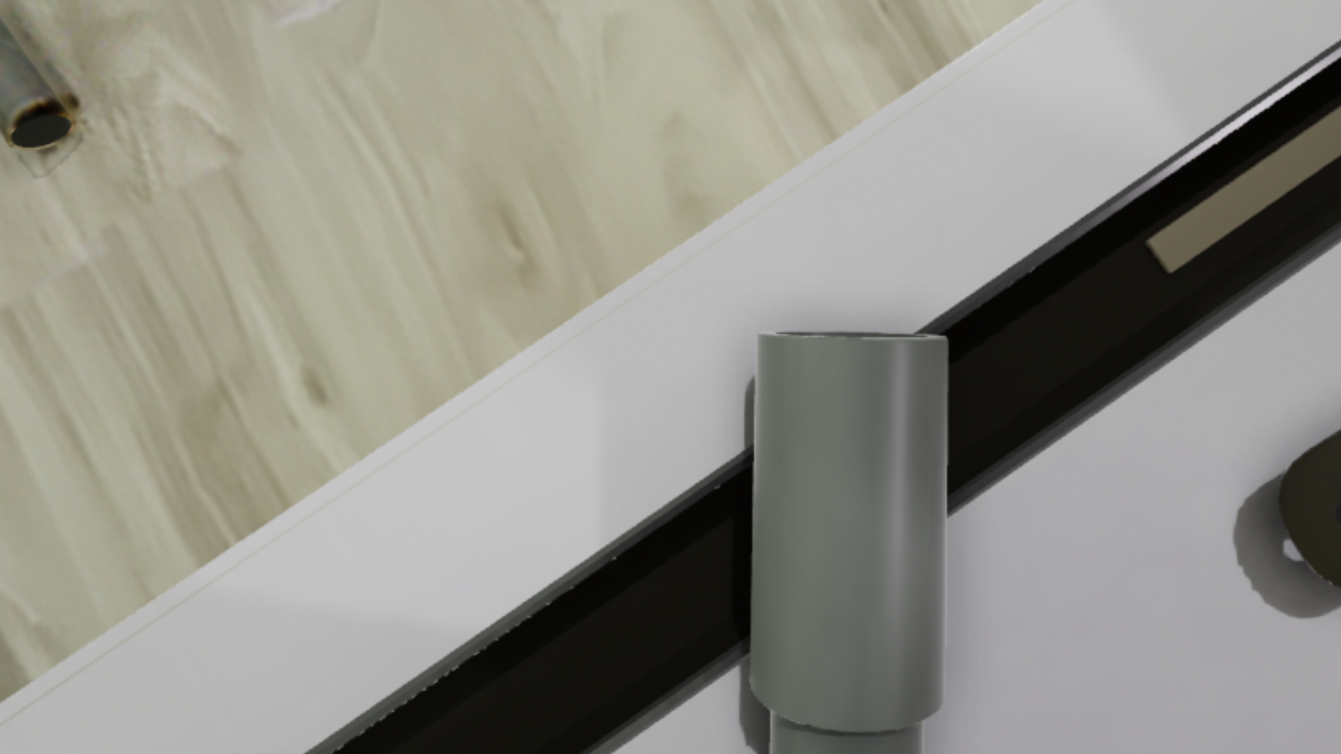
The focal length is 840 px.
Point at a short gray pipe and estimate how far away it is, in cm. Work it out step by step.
Position in the image: (887, 547)
Edges: (770, 710), (935, 713)
Size in the image = √((935 - 770)² + (713 - 710)²) = 165 px
Real size ≈ 2.1 cm
Depth = focal length × real size / size in the image = 840 × 2.1 / 165 = 10.7 cm
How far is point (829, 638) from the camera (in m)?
0.104
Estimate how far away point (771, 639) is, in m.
0.109
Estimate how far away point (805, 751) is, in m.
0.107
